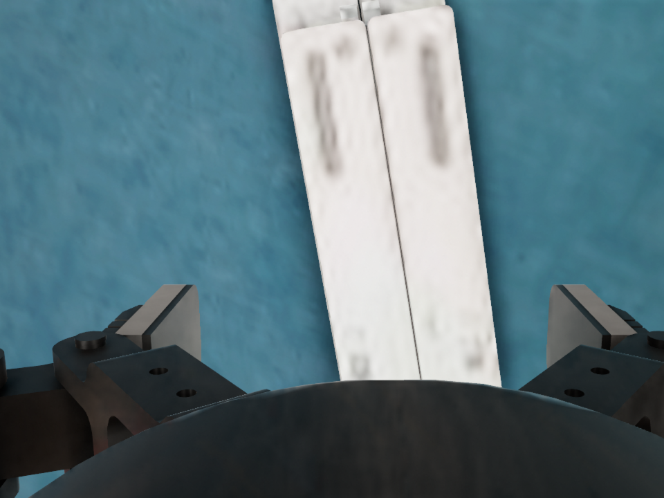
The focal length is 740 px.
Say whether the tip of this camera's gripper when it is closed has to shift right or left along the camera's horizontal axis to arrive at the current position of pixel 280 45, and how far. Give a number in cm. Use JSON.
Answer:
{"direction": "left", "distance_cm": 2.8}

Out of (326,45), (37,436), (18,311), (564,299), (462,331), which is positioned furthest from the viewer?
(18,311)

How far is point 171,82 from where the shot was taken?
11.01 inches

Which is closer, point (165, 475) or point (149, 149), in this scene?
point (165, 475)

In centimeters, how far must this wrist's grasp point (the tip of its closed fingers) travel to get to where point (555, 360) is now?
4.2

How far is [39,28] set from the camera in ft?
0.910

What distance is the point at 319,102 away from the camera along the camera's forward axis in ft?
0.867

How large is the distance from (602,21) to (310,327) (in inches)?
6.31

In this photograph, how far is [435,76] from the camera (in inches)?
10.25

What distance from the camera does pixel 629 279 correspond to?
28.8 centimetres

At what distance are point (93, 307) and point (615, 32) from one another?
0.226 metres

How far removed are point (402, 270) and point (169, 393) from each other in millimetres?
190

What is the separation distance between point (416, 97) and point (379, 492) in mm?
240

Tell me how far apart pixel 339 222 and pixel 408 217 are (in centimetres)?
2.5

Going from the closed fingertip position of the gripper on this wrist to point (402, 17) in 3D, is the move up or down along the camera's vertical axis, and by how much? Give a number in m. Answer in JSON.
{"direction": "up", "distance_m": 0.097}

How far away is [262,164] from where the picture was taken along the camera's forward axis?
285 mm

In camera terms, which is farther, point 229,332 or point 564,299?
point 229,332

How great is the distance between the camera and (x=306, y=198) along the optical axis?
287 millimetres

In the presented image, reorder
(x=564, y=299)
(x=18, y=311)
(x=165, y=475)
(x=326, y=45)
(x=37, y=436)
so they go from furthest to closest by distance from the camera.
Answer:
(x=18, y=311) > (x=326, y=45) > (x=564, y=299) > (x=37, y=436) > (x=165, y=475)

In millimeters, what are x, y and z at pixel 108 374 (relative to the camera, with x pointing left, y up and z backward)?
(30, -17, -100)

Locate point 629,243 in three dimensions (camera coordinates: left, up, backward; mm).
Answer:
(-117, 2, -285)

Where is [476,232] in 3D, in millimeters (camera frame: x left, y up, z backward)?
(-53, 6, -272)

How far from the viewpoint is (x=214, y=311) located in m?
0.299

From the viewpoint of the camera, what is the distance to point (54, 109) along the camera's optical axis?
284 millimetres

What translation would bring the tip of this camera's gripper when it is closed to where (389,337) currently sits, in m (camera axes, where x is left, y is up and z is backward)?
(-0.012, -0.017, -0.109)

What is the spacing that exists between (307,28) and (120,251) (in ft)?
0.372
